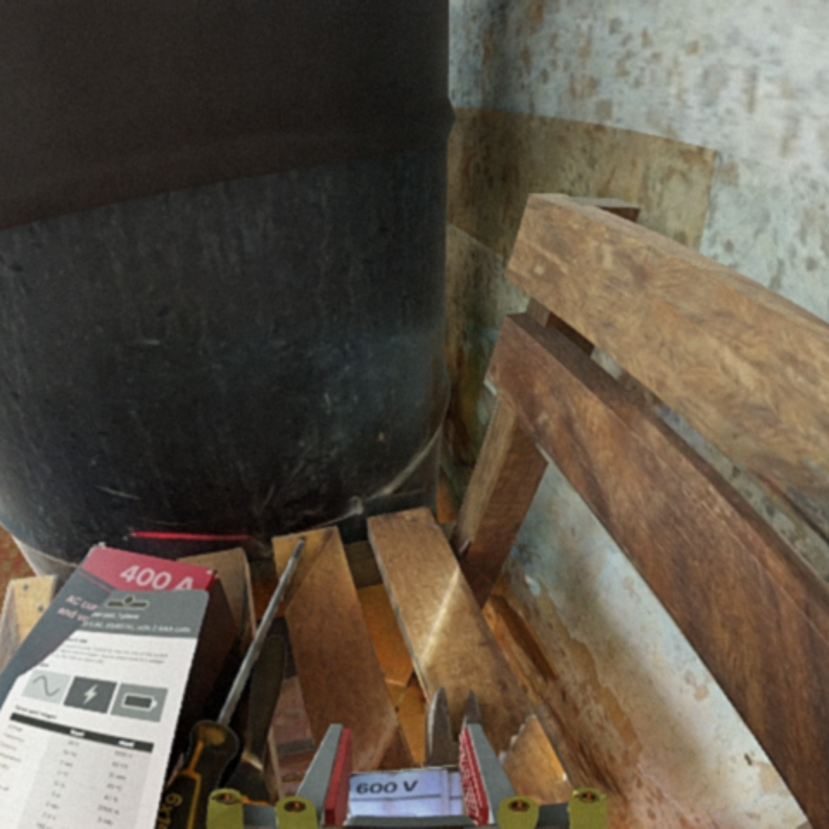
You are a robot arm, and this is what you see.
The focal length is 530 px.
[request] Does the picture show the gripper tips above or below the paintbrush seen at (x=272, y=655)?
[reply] below
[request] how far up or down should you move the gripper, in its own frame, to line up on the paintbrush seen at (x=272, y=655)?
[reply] 0.011 m down
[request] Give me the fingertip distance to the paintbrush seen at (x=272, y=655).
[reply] 0.165 m
